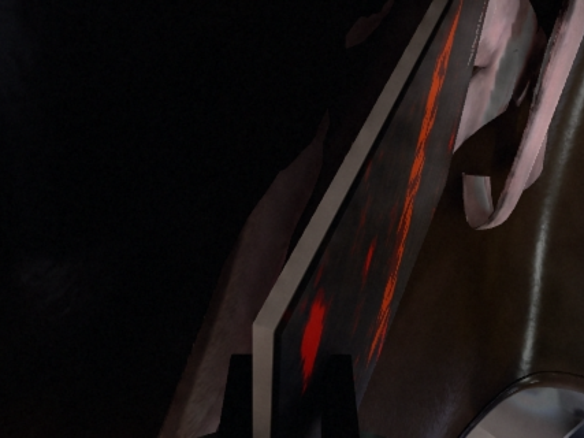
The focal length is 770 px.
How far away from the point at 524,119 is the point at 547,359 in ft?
0.544

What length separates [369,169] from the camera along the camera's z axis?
0.483 feet

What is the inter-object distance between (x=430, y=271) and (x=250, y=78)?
0.765 ft

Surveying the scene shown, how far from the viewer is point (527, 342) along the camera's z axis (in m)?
0.500

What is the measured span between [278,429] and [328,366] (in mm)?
32

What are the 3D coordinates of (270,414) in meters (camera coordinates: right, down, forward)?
(-0.004, 0.033, 0.132)

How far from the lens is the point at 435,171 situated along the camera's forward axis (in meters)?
0.285

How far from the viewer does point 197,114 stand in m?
0.190

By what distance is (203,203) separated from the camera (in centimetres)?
20.8

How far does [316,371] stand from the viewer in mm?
157

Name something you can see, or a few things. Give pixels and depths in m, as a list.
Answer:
- magazine [301,322]: 0.128 m

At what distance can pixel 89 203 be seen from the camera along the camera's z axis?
0.571 ft

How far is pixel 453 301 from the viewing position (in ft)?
1.455

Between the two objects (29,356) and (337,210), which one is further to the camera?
(29,356)

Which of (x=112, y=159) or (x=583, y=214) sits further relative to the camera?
(x=583, y=214)

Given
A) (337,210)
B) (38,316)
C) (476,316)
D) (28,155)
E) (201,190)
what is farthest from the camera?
(476,316)

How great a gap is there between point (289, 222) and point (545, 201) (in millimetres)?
269

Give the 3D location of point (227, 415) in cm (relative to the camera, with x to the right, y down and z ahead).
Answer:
(-1.3, 3.8, 15.1)
